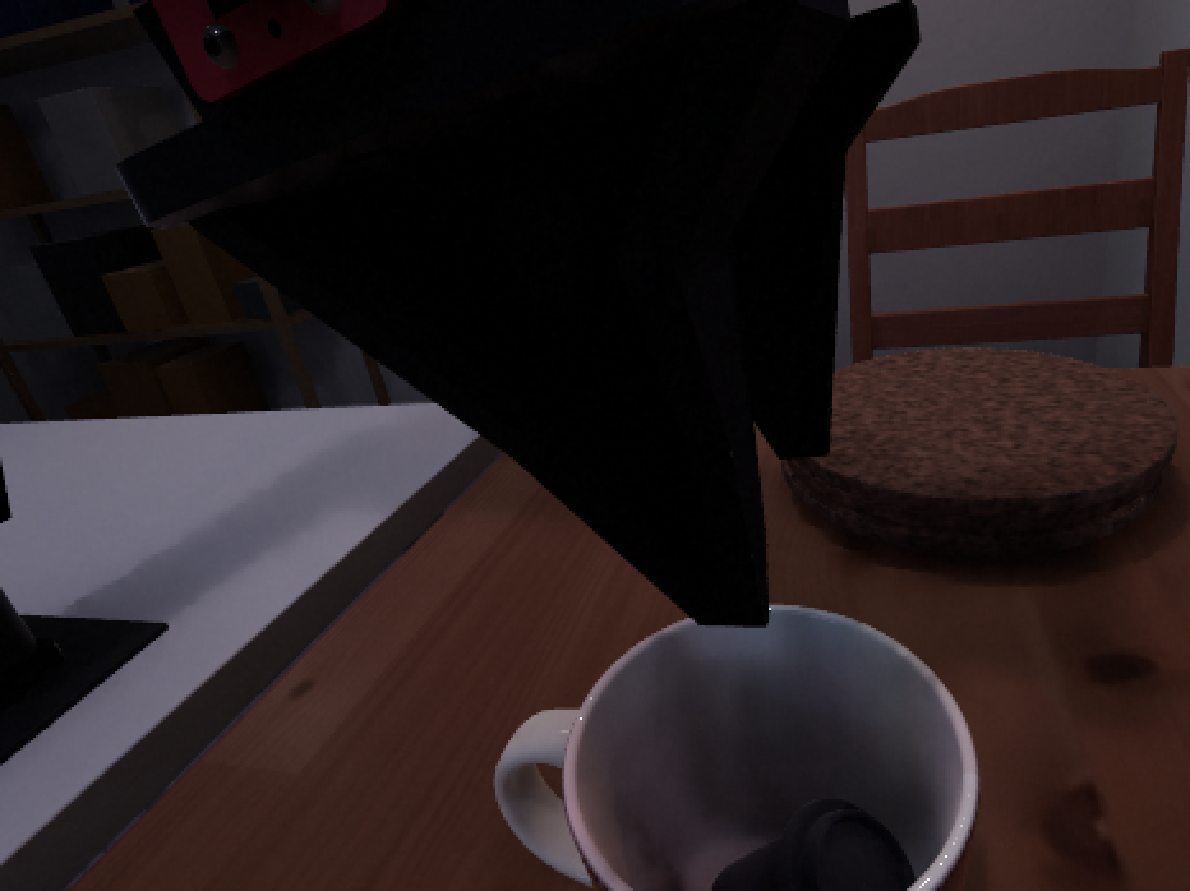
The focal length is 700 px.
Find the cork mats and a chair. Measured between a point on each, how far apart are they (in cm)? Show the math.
Cork mats: at (994, 545), depth ≈ 30.3 cm
Chair: at (994, 105), depth ≈ 91.3 cm
Offset across the image ≈ 54.5 cm
Depth offset = 91.3 - 30.3 = 61.0 cm
Total distance = sqrt(offset across the image^2 + depth offset^2) = sqrt(54.5^2 + 61.0^2) = 81.8 cm
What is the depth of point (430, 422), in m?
0.510
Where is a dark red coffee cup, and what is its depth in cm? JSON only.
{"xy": [670, 741], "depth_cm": 18.2}
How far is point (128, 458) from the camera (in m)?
0.536
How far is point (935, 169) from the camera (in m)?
1.829
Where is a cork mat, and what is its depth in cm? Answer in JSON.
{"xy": [1071, 417], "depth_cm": 34.9}
